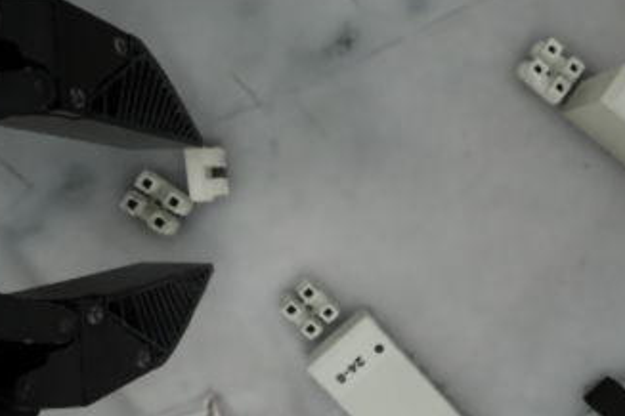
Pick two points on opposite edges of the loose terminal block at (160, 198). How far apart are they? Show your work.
Real size ≈ 1.8 cm
Endpoints: (145, 220), (170, 185)
Size in the image = sqrt((170 - 145)^2 + (220 - 185)^2) = 43 px
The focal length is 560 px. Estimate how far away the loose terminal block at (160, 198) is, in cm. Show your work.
Depth = focal length * real size / size in the image = 560 * 1.8 / 43 = 23.4 cm
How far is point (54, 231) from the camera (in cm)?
23.7
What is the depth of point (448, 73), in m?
0.25
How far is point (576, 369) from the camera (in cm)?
27.5
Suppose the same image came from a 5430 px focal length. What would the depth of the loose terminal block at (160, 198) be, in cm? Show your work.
Depth = focal length * real size / size in the image = 5430 * 1.8 / 43 = 227.3 cm
